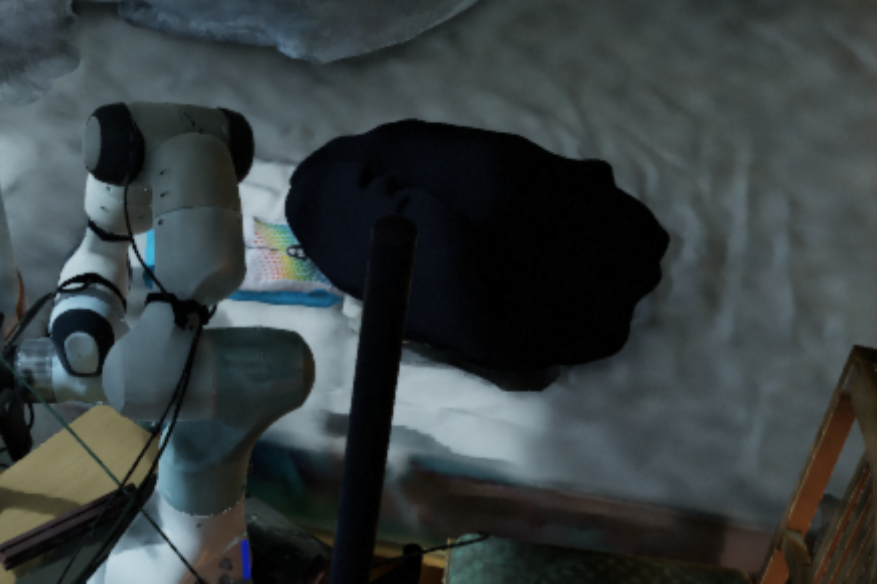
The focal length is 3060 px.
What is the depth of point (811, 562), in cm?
418.3
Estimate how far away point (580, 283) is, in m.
4.360
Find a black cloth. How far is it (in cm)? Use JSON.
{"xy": [524, 239], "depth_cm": 440.9}
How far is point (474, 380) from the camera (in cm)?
438.2
